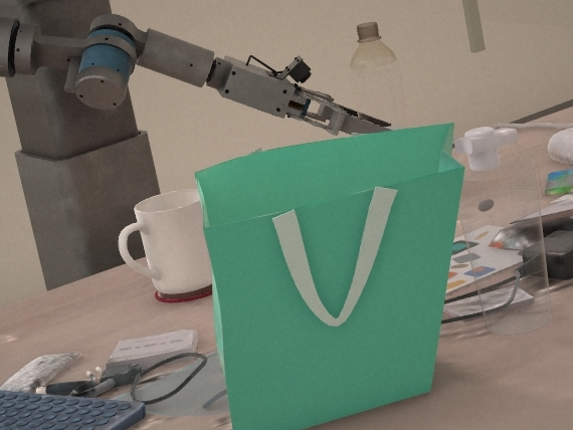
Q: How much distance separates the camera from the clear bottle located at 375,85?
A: Roughly 2.51 m
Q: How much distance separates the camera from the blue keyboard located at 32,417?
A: Roughly 2.09 m
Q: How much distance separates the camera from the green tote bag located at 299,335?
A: Roughly 1.88 m
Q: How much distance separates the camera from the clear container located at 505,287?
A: Roughly 2.06 m
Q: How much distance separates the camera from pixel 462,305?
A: Roughly 2.18 m
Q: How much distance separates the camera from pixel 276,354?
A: Roughly 1.89 m
